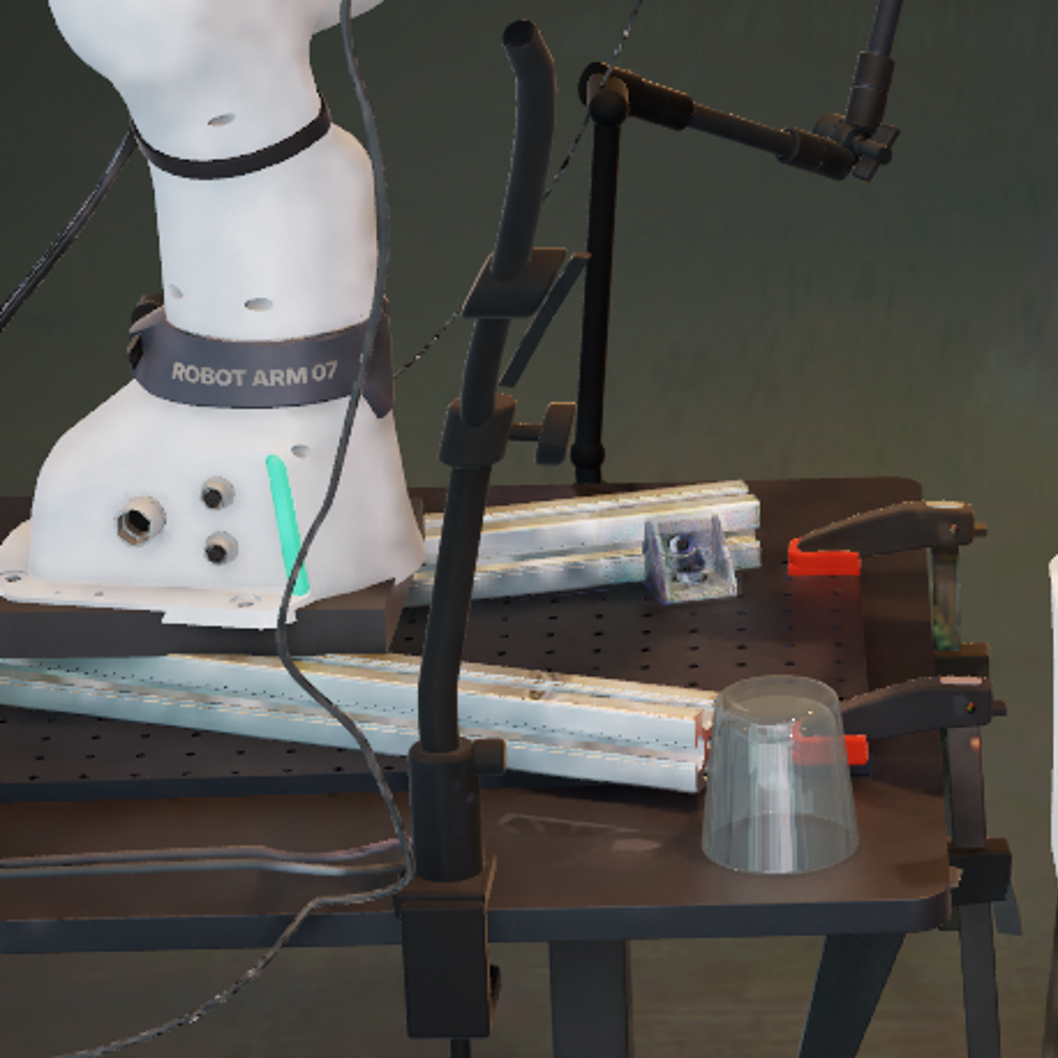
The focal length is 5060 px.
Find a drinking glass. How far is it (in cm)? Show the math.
Location: (779, 768)
Edges: (780, 674), (780, 875)
Size in pixels = 875 - 674 = 201 px
Real size: about 10.0 cm
Distance from the camera = focal length * real size / size in pixels = 5060 * 10.0 / 201 = 251.7 cm
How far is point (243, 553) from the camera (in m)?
2.58
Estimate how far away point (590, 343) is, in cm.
294.1
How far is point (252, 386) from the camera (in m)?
2.55
